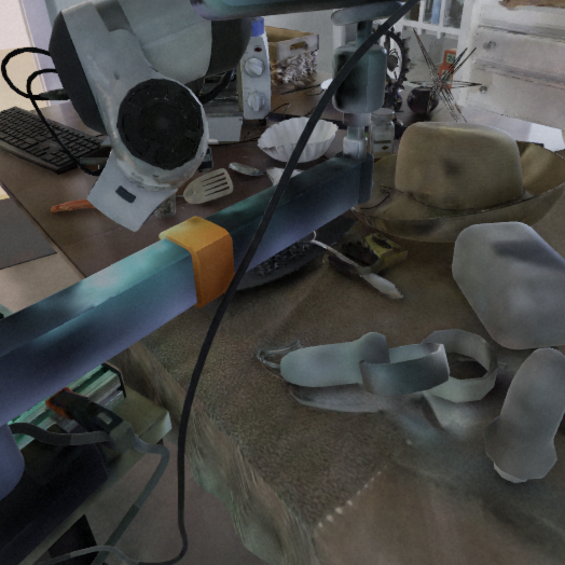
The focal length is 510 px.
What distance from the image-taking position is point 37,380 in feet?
0.578

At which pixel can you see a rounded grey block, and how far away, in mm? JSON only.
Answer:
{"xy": [534, 279], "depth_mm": 512}

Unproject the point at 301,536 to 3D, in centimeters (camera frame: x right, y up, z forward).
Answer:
(1.6, -20.5, 43.1)

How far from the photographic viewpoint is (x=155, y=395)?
0.610 metres

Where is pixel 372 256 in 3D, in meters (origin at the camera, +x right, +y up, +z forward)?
(0.123, 0.037, 0.689)

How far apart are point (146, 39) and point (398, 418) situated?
0.412 m

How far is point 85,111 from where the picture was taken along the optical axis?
43.2 centimetres

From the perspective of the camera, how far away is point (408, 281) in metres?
0.667

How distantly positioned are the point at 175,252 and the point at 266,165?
2.663 feet

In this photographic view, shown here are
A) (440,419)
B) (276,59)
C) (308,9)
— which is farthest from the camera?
(276,59)

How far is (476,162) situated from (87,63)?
0.498m

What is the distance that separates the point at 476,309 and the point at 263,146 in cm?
57.5

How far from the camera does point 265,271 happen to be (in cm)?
68.0

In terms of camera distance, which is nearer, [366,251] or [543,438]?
[543,438]

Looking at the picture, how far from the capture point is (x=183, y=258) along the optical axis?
0.208 metres

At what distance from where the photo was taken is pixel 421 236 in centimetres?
66.9

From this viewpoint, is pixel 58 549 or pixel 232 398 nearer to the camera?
pixel 232 398

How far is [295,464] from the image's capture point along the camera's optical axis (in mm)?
459
